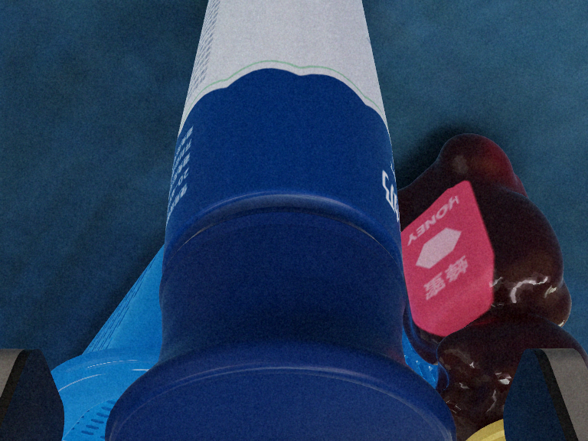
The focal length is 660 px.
I need to center on the point at x=488, y=402. Shift left or right? -> The point at x=488, y=402 lies to the gripper's right.
What distance along the pointing axis separates the jaws from the point at x=442, y=195 in metres? -> The along-axis distance from the fingertips to the point at x=442, y=195 works out to 0.127 metres.
The point at x=442, y=195, left or right of the fingertips, and how much in metres? -> For the fingers to line up with the point at x=442, y=195, the hand should shift 0.057 metres right.
